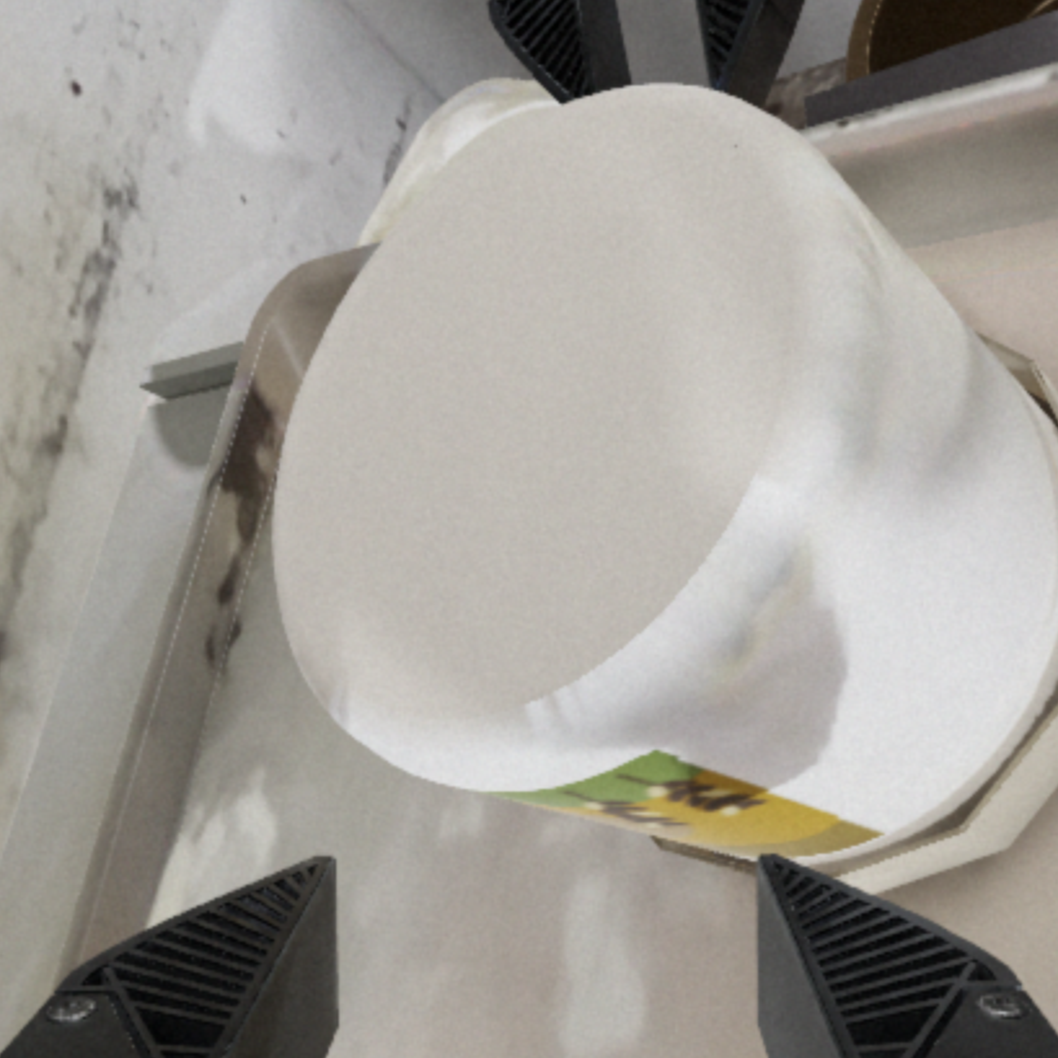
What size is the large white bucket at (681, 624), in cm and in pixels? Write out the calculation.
Actual span ≈ 19.5 cm
Edges: (380, 243), (1003, 850)
Span in pixels = √((1003 - 380)² + (850 - 243)²) = 870 px
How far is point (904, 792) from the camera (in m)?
0.25
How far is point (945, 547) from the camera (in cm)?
21.4
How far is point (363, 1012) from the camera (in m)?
0.38
